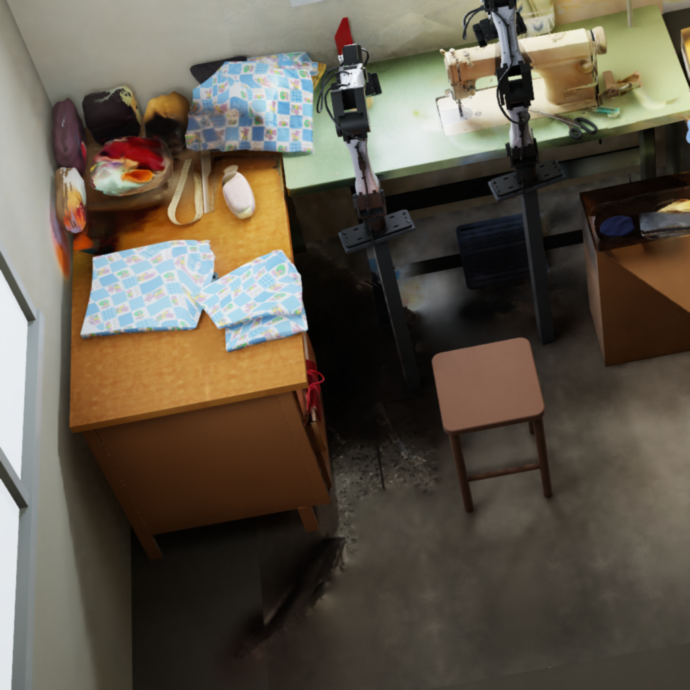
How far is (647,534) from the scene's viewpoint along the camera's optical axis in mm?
4520

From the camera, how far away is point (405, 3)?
4772 millimetres

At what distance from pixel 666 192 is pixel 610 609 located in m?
1.26

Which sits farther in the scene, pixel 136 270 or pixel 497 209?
pixel 497 209

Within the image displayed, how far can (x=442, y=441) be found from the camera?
4.86 meters

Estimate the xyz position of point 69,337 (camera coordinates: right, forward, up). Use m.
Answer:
(-0.810, 4.564, 0.023)

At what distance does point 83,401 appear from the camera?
4254mm

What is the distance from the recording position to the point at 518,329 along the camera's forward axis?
5.09 metres

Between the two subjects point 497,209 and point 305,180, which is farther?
point 497,209

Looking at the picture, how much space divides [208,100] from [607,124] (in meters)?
1.20

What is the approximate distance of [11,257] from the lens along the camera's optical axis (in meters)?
4.11

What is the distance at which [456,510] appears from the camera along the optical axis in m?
4.69

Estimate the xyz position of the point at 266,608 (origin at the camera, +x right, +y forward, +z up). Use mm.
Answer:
(-232, 4592, -779)

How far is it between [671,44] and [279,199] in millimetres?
1293

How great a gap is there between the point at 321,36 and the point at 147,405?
136.6 cm

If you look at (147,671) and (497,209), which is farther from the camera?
(497,209)

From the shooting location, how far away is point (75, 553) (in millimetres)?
4179
